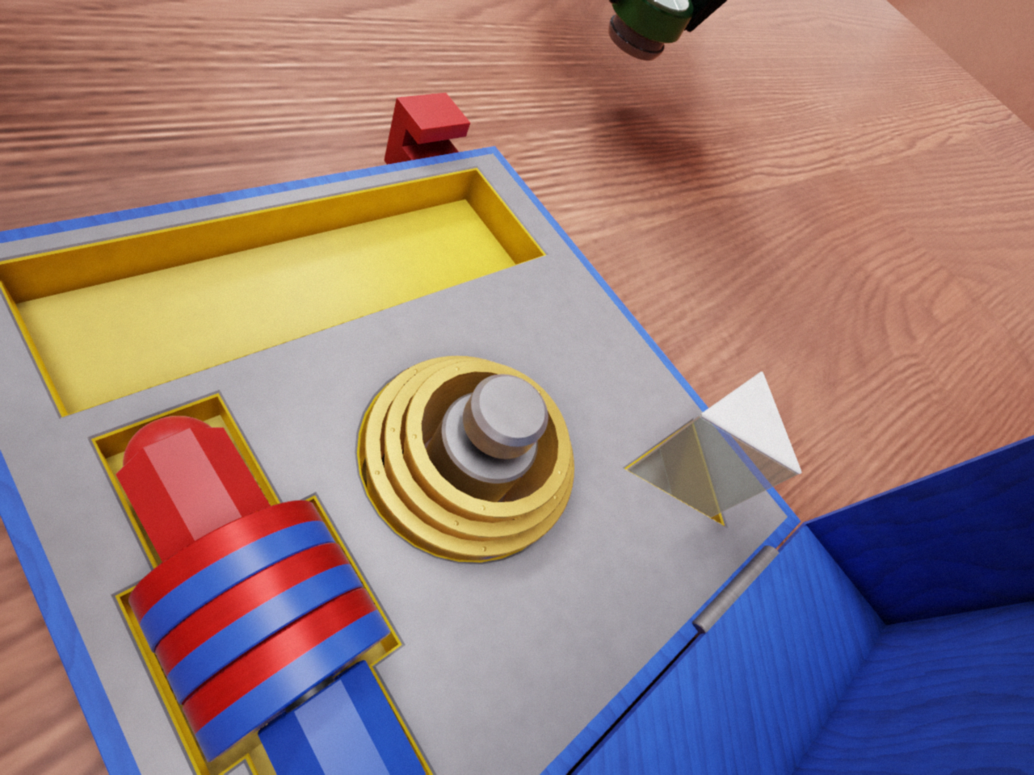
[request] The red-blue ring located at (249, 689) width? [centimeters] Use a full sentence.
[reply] The real-world width of the red-blue ring located at (249, 689) is close to 1.1cm.
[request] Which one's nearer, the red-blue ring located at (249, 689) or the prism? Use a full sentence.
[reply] In the depth comparison of the red-blue ring located at (249, 689) and the prism, the closer one is the red-blue ring.
